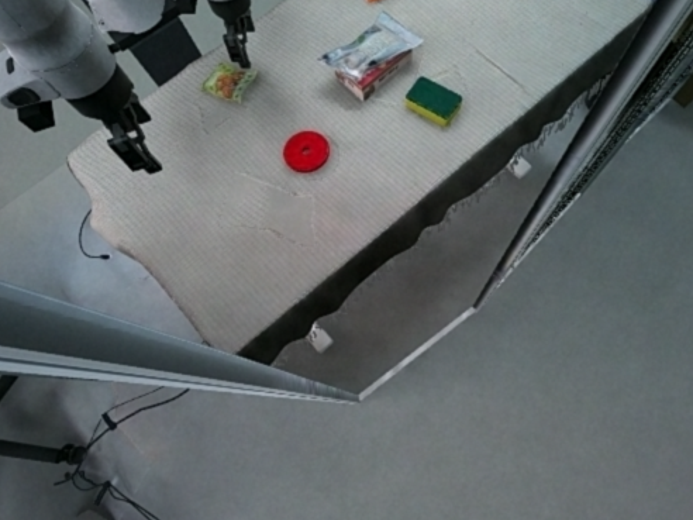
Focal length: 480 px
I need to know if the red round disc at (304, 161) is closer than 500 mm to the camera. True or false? false
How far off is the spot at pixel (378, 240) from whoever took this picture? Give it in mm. 953
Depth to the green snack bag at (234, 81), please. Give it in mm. 1083
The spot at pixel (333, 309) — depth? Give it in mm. 1068
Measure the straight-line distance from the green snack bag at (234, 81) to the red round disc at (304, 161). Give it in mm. 262
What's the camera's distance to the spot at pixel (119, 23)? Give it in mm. 1130
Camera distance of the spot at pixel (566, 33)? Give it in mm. 1028
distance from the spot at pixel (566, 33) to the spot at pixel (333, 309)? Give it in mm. 804
